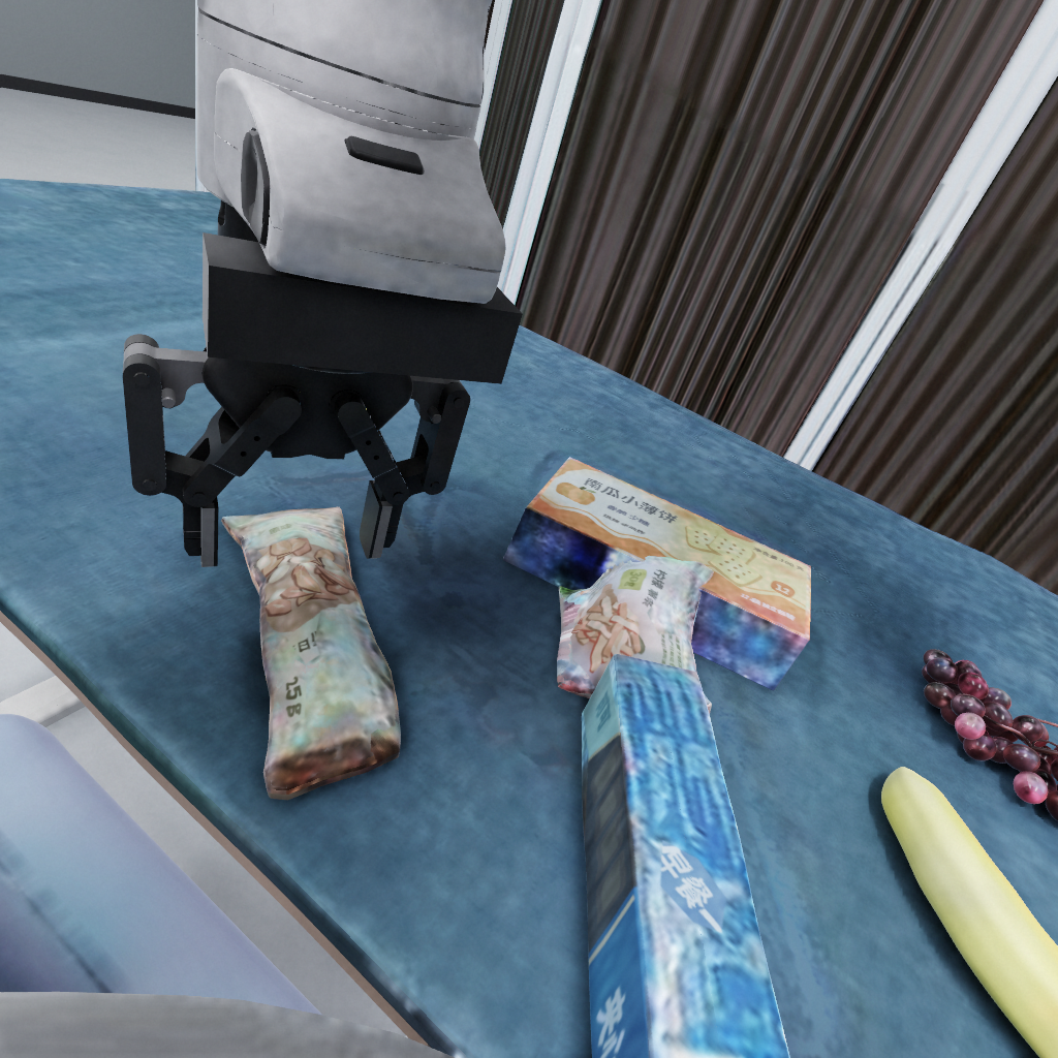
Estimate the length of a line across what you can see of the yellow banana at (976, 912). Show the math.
Real size ~ 3.7 cm
Edges: (949, 933), (1012, 886)
Size in the image = sqrt((1012 - 949)**2 + (933 - 886)**2) = 79 px
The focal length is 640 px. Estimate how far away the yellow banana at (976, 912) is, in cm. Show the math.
Depth = focal length * real size / size in the image = 640 * 3.7 / 79 = 30.0 cm
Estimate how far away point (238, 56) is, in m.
0.18
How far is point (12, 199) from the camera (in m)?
0.75
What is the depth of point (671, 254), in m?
0.88
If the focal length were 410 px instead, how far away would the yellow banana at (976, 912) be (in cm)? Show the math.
Depth = focal length * real size / size in the image = 410 * 3.7 / 79 = 19.2 cm
